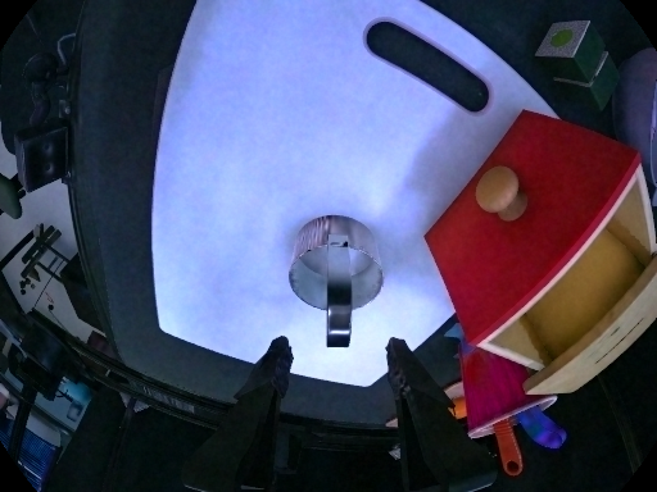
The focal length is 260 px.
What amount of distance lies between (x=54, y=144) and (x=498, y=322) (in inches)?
11.78

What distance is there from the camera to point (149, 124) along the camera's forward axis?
0.435 feet

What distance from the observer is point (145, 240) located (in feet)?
0.613

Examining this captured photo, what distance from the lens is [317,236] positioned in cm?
15.0

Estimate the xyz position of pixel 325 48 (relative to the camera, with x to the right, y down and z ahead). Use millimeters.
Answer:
(-2, -102, 109)

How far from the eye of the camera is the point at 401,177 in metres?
0.152

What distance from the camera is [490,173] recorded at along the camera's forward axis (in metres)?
0.103

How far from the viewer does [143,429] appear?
410 millimetres

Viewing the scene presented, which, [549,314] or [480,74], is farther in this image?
[549,314]

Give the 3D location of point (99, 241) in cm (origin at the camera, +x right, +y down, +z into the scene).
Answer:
(-22.2, -0.4, 18.7)

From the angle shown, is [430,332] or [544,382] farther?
[430,332]

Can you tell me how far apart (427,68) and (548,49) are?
86 mm

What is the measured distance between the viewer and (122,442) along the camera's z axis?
332 mm

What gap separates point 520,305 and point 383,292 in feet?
0.420

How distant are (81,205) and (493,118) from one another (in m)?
0.335

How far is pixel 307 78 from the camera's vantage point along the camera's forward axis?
0.119 meters

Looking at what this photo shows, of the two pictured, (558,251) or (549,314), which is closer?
(558,251)
